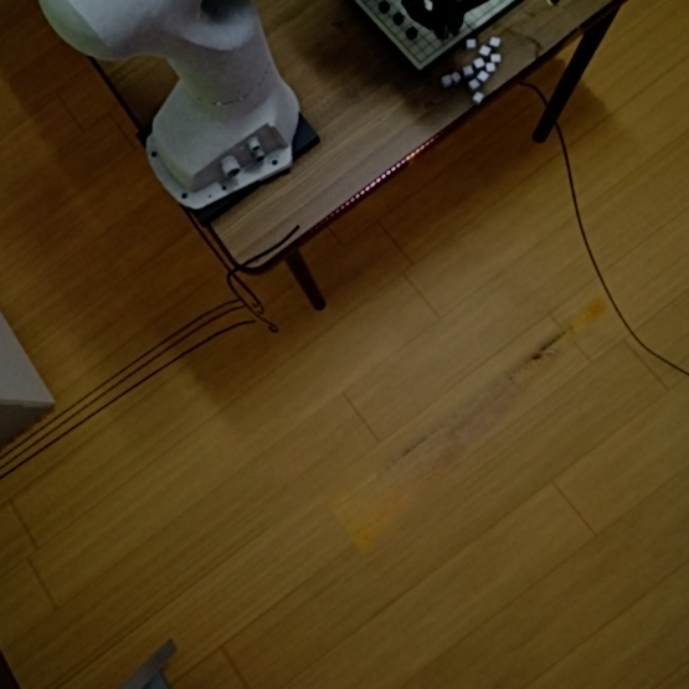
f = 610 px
What is the distance between the camera and the spot at pixel (x=73, y=287) (metres)? Digits only.
1.6
what depth is the spot at pixel (x=229, y=314) at
[metres] Digits only.
1.6
Taking depth into account, what's the distance between the spot at pixel (x=229, y=314) and the spot at pixel (x=666, y=215) (metres)? Digits only.
1.1
In this picture, how far from the camera is the spot at pixel (x=309, y=257) (metres)? Digits only.
1.6
The spot at pixel (x=561, y=675) is how far from the camera (metres)? Digits only.
1.4
Please tell me the depth of the spot at pixel (x=135, y=538) as seen from the camera. [metres] Digits only.
1.5
Depth to the spot at pixel (x=666, y=215), please. [metres] Digits only.
1.5
For this image, determine the depth of the spot at pixel (x=355, y=503). [metres] Digits only.
1.5
